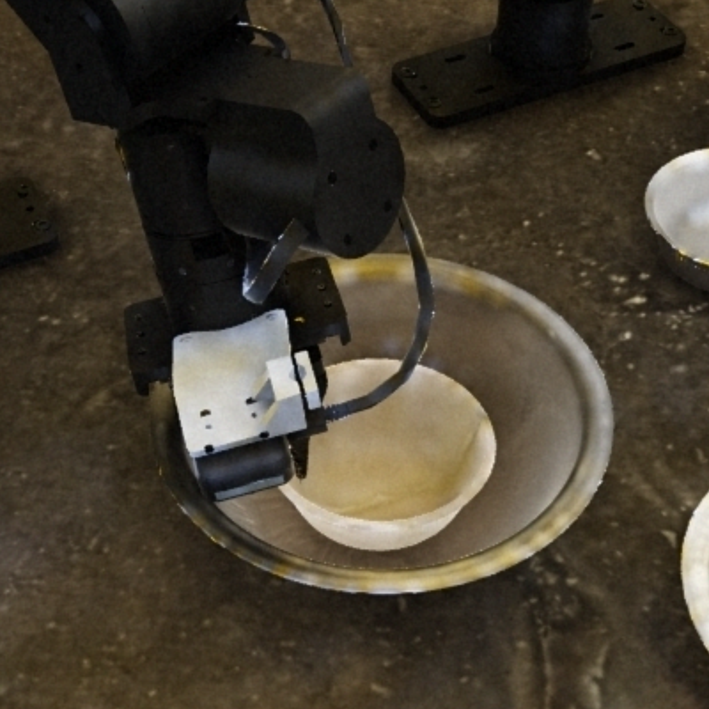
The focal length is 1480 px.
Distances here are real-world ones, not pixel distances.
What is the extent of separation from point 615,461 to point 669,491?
0.032 meters

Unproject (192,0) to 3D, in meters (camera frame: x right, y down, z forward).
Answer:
(-0.065, -0.140, 0.593)

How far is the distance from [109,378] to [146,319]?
14.5 centimetres

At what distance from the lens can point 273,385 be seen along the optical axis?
1.985ft

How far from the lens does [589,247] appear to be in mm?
915

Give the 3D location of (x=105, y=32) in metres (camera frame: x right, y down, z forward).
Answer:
(-0.097, -0.125, 0.577)

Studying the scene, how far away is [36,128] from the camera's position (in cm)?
100.2

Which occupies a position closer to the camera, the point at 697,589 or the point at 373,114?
the point at 373,114

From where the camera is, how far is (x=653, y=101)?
101.7cm

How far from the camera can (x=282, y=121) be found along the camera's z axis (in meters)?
0.568

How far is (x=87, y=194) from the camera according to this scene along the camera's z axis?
953mm

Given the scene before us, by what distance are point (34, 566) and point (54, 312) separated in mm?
187

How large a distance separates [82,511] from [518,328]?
247 mm

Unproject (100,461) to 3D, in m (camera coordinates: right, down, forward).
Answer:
(-0.138, 0.058, 0.794)

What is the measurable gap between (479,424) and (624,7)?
447 millimetres

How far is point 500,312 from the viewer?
780 mm

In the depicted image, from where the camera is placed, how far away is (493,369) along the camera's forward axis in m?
0.792

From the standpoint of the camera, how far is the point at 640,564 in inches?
29.43

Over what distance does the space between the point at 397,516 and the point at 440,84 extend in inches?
14.55
